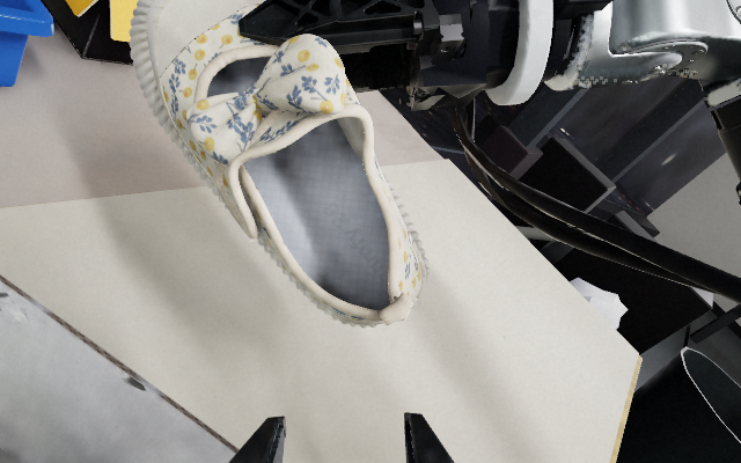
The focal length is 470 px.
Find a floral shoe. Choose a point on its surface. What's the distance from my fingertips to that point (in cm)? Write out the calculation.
Where the fingertips would meet: pixel (345, 420), depth ≈ 10.1 cm
Floral shoe: pixel (290, 119), depth ≈ 16.4 cm
Forward = object depth - fingertip depth = 16.4 - 10.1 = 6.3 cm
Right of the fingertips ≈ -2.2 cm
Down from the fingertips ≈ -7.9 cm
Distance = √(forward² + right² + down²) = √(6.3² + (-2.2)² + (-7.9)²) = 10.3 cm
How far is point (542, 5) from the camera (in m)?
0.191
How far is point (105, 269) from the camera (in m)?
0.290
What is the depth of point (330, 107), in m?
0.153
